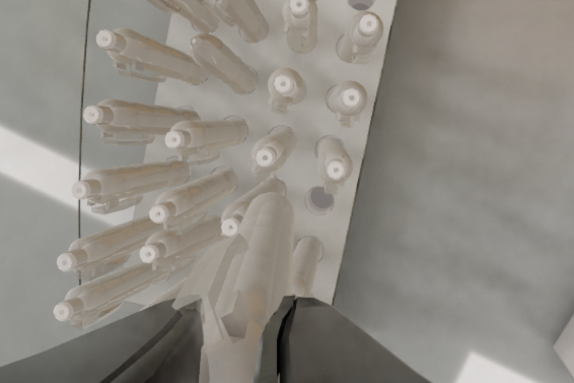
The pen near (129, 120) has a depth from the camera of 23.3 centimetres.
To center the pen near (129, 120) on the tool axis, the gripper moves 3.9 centimetres left and 2.8 centimetres down.
